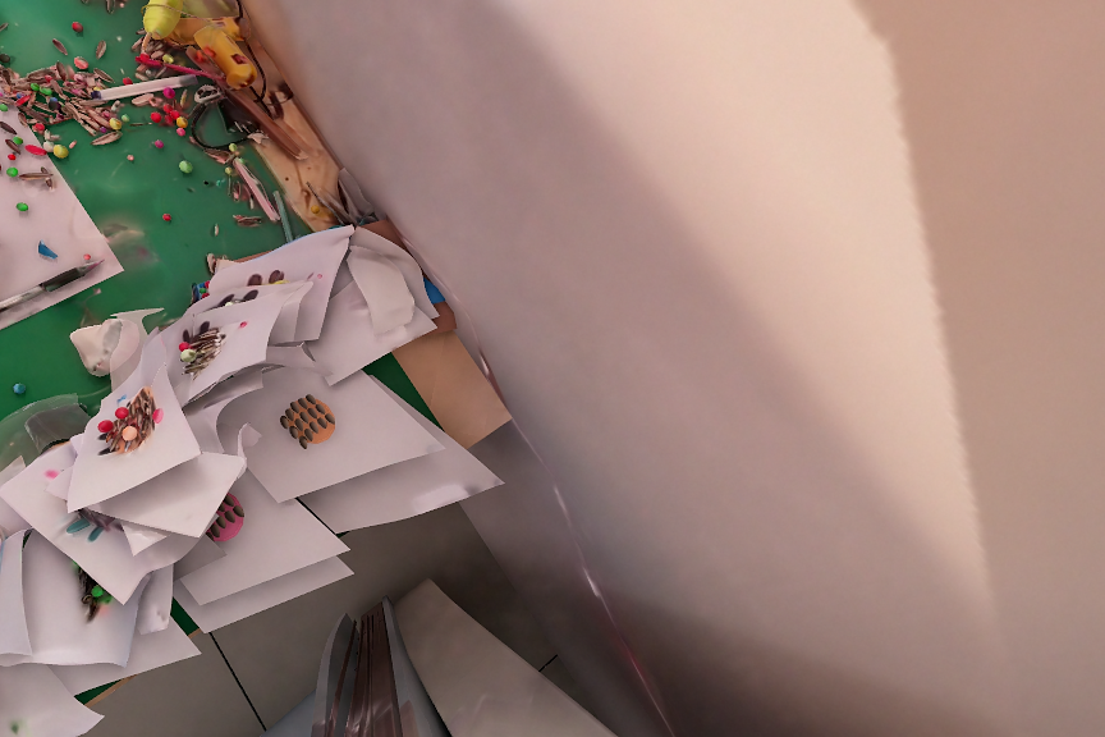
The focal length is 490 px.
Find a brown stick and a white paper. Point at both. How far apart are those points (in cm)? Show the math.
Brown stick: at (248, 108), depth: about 61.0 cm
White paper: at (384, 283), depth: about 55.2 cm
Offset in the image plane: about 29.0 cm
Depth offset = 61.0 - 55.2 = 5.8 cm
Distance = sqrt(offset in the image plane^2 + depth offset^2) = sqrt(29.0^2 + 5.8^2) = 29.6 cm
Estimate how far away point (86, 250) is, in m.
0.54
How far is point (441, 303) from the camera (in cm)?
57.3
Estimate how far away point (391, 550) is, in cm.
121.9
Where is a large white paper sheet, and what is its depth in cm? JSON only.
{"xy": [73, 230], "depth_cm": 53.8}
